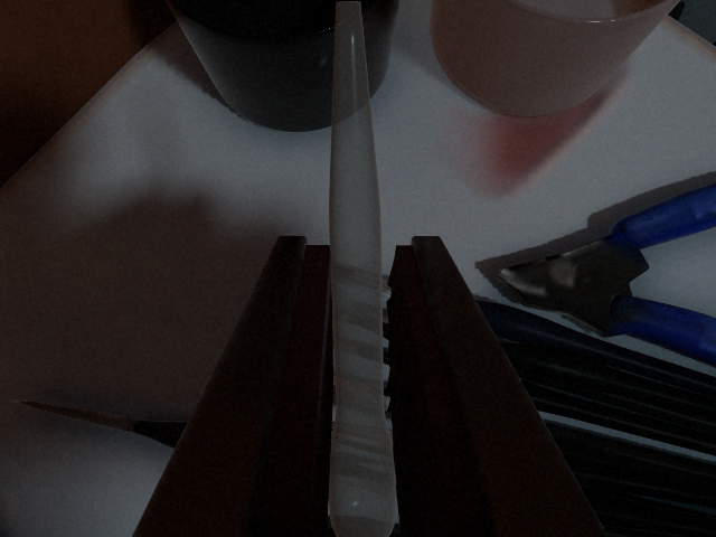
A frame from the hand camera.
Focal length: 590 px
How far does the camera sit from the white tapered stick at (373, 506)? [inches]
3.2 in
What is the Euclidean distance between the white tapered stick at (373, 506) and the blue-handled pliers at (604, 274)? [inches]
4.5 in
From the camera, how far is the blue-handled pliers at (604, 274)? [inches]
6.6 in
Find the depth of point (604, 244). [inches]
6.7 in
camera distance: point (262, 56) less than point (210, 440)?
No
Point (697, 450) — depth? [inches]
6.5 in
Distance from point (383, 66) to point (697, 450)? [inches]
5.6 in
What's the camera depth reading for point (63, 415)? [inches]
6.6 in
